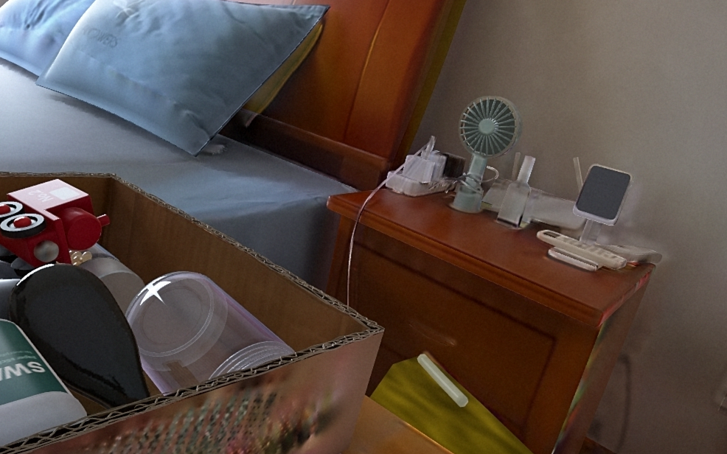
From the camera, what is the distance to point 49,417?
16.8 cm

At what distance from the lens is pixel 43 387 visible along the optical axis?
0.180 meters

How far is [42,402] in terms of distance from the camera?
0.567ft

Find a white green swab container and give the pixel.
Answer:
[11,370]

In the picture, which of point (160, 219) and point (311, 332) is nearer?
point (311, 332)

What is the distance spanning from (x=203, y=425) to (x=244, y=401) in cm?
1.6

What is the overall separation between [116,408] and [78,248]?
0.163 meters

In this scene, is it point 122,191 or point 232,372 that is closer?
point 232,372

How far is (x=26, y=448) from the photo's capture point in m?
0.136

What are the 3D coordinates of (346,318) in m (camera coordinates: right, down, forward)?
(-0.008, 0.043, 0.255)

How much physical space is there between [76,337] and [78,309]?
1.3 centimetres

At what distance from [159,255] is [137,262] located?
2.7 cm

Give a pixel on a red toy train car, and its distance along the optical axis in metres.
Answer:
[57, 206], 0.291 metres

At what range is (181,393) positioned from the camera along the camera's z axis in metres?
0.172

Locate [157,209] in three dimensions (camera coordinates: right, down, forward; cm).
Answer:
(-13.3, -1.1, 35.1)

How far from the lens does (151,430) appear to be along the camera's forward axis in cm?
16.5

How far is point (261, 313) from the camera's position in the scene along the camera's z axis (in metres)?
0.294

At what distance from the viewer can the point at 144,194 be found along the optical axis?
1.192 ft

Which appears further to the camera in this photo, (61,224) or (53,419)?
(61,224)
